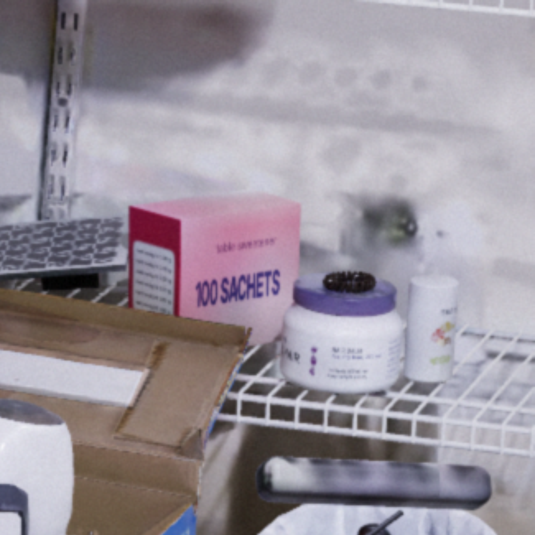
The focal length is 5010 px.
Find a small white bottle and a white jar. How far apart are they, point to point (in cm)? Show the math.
Small white bottle: at (425, 302), depth ~ 429.0 cm
White jar: at (315, 338), depth ~ 425.6 cm
Difference across the image ~ 10.2 cm
Depth difference = 429.0 - 425.6 = 3.4 cm
Total distance = sqrt(difference across the image**2 + depth difference**2) = sqrt(10.2**2 + 3.4**2) = 10.8 cm
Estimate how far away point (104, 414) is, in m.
4.25
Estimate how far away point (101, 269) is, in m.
4.35
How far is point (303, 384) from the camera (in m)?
4.28
